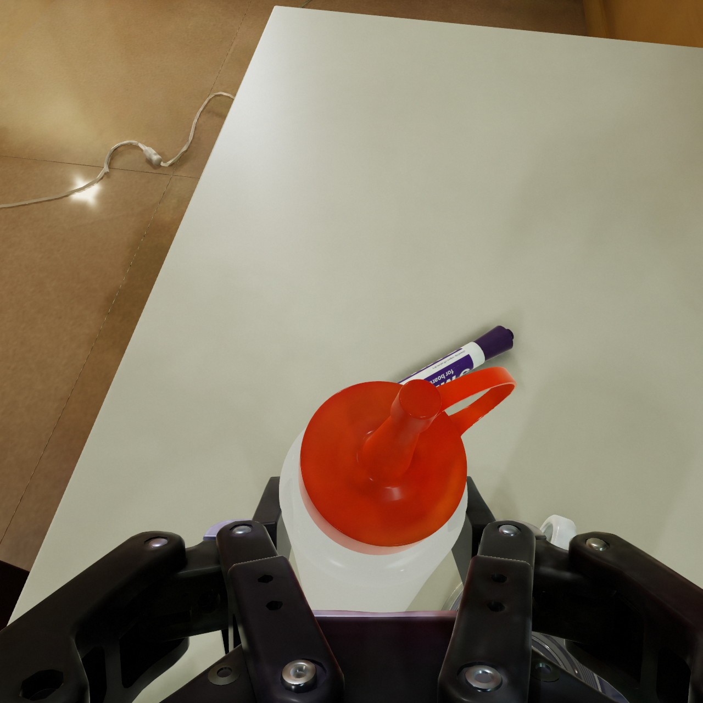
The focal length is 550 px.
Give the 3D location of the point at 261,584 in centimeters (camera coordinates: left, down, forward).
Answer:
(1.6, 4.3, 10.1)

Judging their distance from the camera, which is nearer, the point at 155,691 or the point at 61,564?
the point at 155,691

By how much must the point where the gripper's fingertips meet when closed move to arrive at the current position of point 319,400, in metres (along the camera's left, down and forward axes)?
(0.027, -0.017, 0.187)

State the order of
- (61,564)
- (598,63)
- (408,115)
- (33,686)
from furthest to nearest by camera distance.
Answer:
(598,63)
(408,115)
(61,564)
(33,686)

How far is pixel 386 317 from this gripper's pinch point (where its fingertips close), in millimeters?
237

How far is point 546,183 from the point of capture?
0.49 m

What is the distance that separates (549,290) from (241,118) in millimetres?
326

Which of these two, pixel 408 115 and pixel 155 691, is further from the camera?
pixel 408 115

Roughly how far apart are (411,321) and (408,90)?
28.4 cm

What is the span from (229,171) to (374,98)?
6.74 inches

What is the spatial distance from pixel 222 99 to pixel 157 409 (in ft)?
5.63

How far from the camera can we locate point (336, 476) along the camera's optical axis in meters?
0.13

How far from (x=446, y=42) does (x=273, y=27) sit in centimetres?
19.1

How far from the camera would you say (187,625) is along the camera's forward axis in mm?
124

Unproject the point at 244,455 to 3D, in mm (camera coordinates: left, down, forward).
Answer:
(67, 65, 346)

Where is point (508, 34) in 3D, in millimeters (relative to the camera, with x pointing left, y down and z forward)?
(-175, -353, 615)

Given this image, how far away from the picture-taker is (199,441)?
1.148ft

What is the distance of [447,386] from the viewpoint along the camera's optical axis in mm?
110

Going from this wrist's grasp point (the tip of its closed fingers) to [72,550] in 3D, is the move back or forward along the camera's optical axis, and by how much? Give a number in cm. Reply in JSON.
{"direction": "forward", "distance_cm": 13.3}

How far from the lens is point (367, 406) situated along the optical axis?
0.455ft

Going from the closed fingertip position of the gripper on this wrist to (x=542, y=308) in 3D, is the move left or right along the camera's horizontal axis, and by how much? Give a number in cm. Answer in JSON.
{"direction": "right", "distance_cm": 13.7}

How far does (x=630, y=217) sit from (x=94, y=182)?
1.52 metres

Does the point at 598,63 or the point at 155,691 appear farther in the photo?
the point at 598,63

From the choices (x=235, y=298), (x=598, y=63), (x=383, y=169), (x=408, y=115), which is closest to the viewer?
(x=235, y=298)

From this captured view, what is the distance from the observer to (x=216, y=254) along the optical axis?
0.43m

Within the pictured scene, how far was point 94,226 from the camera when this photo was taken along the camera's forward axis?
149.4 centimetres

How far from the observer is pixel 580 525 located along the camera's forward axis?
327 mm
